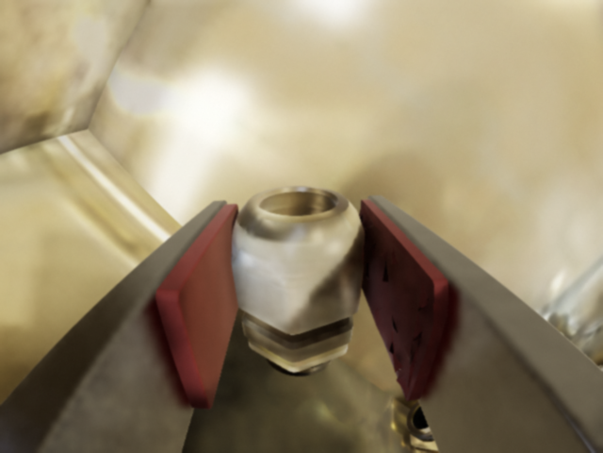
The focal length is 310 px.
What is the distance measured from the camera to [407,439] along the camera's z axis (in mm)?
112

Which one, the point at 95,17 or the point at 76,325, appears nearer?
the point at 76,325

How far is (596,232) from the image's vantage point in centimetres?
8.0

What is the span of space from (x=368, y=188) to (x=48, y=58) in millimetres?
105

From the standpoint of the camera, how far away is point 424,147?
83 millimetres

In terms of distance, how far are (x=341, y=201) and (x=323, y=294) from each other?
0.020m

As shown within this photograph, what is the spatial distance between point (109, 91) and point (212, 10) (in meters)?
0.049

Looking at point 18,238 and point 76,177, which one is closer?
point 18,238

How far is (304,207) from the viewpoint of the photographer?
77 millimetres

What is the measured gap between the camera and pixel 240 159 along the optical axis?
9.5cm

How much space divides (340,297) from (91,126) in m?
0.113

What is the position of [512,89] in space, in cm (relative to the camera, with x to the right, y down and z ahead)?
(6.3, -4.1, 7.0)

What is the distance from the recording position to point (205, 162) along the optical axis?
0.319 ft

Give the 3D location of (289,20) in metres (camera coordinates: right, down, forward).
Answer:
(-0.003, -0.059, 0.075)

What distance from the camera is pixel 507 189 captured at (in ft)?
0.271

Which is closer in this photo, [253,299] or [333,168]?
[253,299]

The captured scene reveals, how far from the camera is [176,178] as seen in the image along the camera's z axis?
101mm
